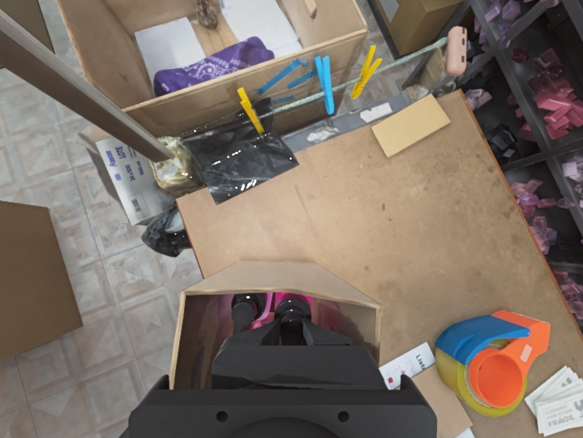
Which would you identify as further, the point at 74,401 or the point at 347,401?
the point at 74,401

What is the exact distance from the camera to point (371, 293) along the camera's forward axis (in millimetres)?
347

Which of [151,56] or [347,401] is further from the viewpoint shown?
[151,56]

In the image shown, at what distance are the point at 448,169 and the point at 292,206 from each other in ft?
1.00

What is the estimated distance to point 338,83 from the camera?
1.368ft

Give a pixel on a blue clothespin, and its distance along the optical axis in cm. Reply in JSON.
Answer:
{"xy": [326, 84], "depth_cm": 34.0}

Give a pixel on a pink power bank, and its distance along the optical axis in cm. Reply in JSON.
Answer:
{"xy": [460, 47], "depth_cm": 35.3}

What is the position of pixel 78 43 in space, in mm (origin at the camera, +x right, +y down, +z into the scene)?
(-310, -256, 314)

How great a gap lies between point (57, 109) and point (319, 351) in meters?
2.04

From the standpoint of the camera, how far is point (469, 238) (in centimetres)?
36.3

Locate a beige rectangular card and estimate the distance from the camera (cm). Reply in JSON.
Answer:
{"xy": [390, 141], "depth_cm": 37.5}

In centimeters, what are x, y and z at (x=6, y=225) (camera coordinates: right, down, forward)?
(-136.7, 3.6, 103.3)

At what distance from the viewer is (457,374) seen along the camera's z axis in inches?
11.38

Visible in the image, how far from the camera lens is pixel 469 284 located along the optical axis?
35.3 centimetres

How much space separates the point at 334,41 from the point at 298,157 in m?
0.18

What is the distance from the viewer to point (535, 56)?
103.0 cm

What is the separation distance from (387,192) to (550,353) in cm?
41.1

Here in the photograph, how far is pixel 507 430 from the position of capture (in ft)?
1.07

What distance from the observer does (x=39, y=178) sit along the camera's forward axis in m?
1.27
